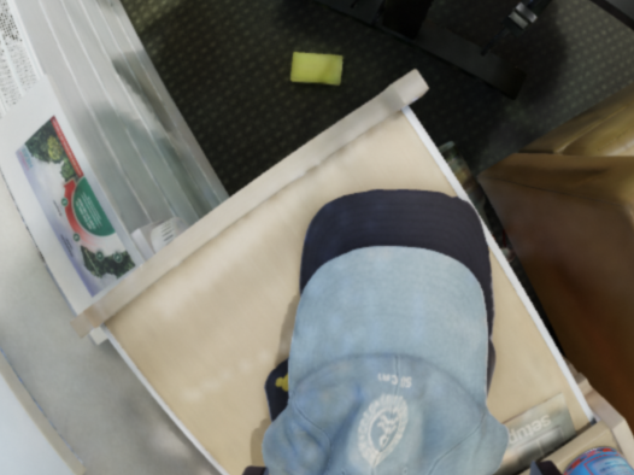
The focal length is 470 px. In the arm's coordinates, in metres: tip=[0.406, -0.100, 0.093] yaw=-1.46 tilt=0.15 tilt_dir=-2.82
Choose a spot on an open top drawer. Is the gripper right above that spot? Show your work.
Open top drawer: at (224, 277)
Where the gripper would land: (377, 312)
Error right in the picture ~ -0.130 m
Error up in the picture ~ 0.007 m
Picture right, in the arm's axes = (cos(yaw), sin(yaw)) = (cos(-1.46), sin(-1.46)) = (0.111, -0.994)
Picture up, in the arm's axes = (-sin(yaw), cos(yaw)) = (0.994, 0.111)
Move = error right * picture right + error up * picture up = -0.130 * (0.111, -0.994) + 0.007 * (0.994, 0.111) = (-0.007, 0.130) m
Goal = tip + move = (0.406, -0.100) + (-0.007, 0.130) = (0.399, 0.030) m
Distance to move = sqrt((-0.007)**2 + 0.130**2) = 0.130 m
Lined up (within 0.02 m)? 0.130 >= 0.02, so no
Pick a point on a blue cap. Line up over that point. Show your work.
Blue cap: at (400, 355)
Where the gripper would land: (377, 312)
Error right in the picture ~ 0.017 m
Error up in the picture ~ -0.032 m
Picture right, in the arm's axes = (cos(yaw), sin(yaw)) = (cos(-1.46), sin(-1.46)) = (0.111, -0.994)
Picture up, in the arm's axes = (-sin(yaw), cos(yaw)) = (0.994, 0.111)
Move = error right * picture right + error up * picture up = 0.017 * (0.111, -0.994) + (-0.032) * (0.994, 0.111) = (-0.030, -0.020) m
Goal = tip + move = (0.406, -0.100) + (-0.030, -0.020) = (0.376, -0.120) m
Distance to move = sqrt((-0.030)**2 + (-0.020)**2) = 0.036 m
Lined up to begin with (within 0.02 m)? 0.036 >= 0.02, so no
